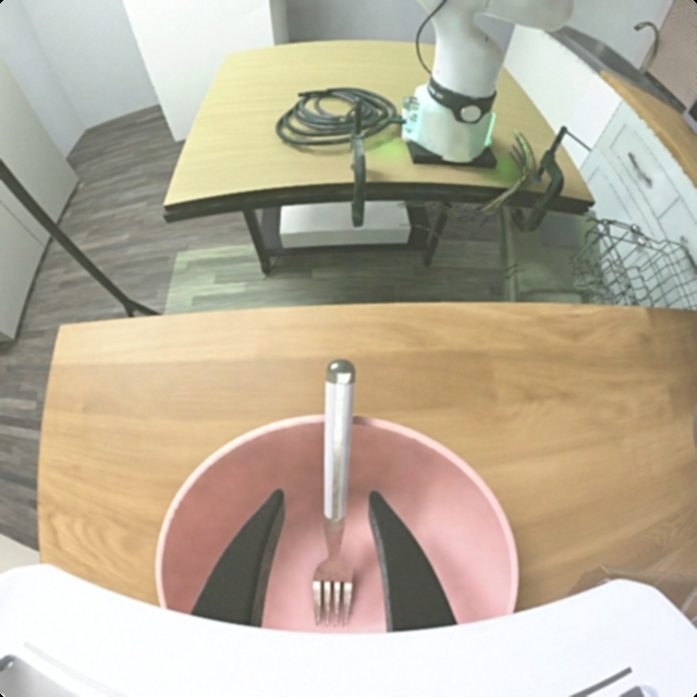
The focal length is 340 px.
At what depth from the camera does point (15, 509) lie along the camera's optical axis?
36.30 inches

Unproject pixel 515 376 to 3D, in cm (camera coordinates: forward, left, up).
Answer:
(27.2, -14.7, -2.4)

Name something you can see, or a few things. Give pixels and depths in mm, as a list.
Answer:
- fork (334, 467): 162 mm
- drawer (656, 185): 626 mm

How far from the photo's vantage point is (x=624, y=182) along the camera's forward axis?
0.756 meters

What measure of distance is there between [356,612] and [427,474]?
125mm

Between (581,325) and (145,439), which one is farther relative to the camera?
(581,325)

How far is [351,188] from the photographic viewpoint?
55.4 centimetres

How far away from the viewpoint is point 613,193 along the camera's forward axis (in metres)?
0.824

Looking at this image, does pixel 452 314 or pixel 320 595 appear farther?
pixel 452 314

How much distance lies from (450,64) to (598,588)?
1.969 feet

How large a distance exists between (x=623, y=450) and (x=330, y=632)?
12.21 inches

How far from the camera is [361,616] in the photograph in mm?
195

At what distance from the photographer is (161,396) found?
0.260 metres

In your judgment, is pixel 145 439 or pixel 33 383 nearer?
pixel 145 439

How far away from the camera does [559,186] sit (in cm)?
48.8

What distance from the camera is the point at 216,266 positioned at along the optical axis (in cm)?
136.2

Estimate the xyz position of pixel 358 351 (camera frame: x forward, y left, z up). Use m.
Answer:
(0.278, -0.008, -0.002)

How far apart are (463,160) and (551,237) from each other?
0.492 metres
